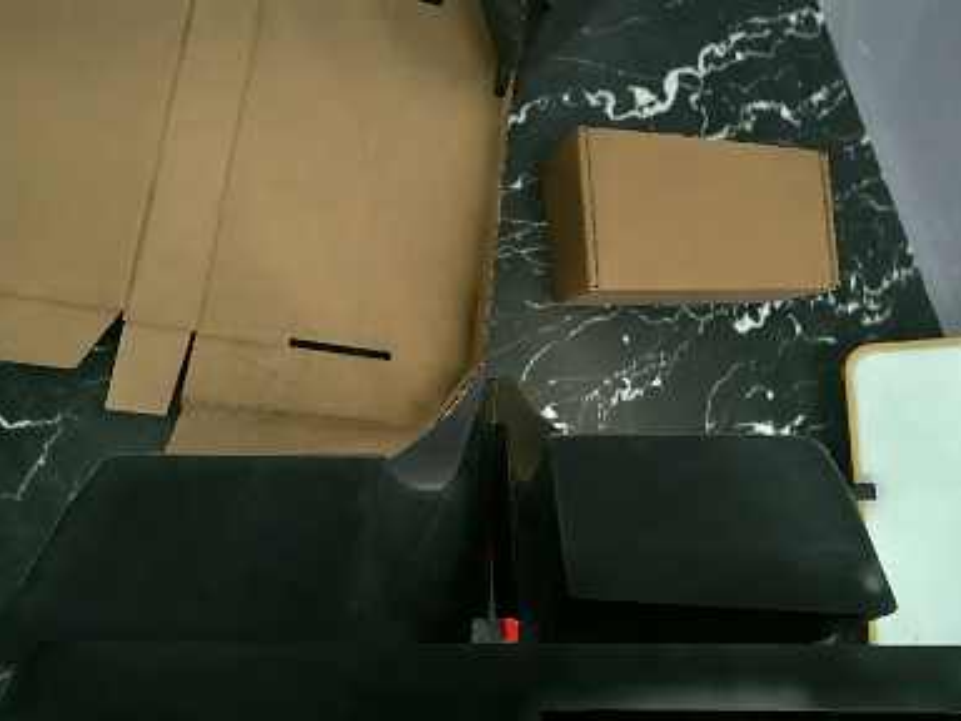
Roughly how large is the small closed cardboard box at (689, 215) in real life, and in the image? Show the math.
Actual size ~ 19.1 cm
Endpoints: (546, 215), (832, 215)
Apparent size = 832 - 546 = 286 px
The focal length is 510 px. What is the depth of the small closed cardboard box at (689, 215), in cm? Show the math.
Distance from the camera = focal length * actual size / apparent size = 510 * 19.1 / 286 = 34.1 cm
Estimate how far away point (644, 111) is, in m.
0.358
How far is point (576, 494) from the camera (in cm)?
3.5
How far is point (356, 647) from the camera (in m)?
0.028
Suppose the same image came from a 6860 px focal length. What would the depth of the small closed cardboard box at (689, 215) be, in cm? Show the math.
Distance from the camera = focal length * actual size / apparent size = 6860 * 19.1 / 286 = 458.1 cm
